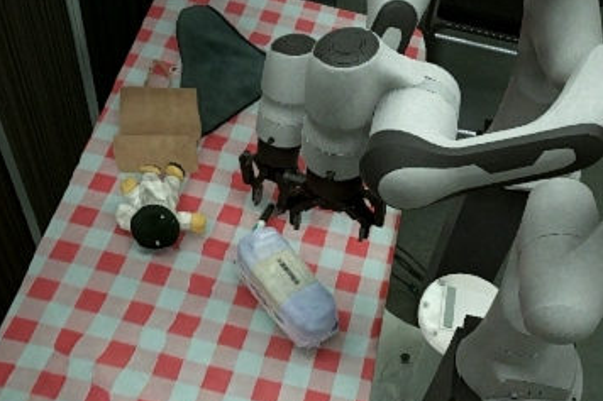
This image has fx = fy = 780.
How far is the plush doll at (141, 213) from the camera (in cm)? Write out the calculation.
Physical size ≈ 11.4 cm
Endpoints: (119, 224), (177, 197)
Size in the image = √((177 - 119)² + (224 - 197)²) = 64 px
Distance = focal length × physical size / size in the image = 780 × 11.4 / 64 = 138.9 cm
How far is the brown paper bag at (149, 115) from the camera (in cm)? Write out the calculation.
Physical size ≈ 15.2 cm
Endpoints: (120, 115), (199, 115)
Size in the image = 199 - 120 = 79 px
Distance = focal length × physical size / size in the image = 780 × 15.2 / 79 = 150.1 cm
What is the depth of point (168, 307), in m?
1.336
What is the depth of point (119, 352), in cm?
127.3
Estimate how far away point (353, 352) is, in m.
1.339
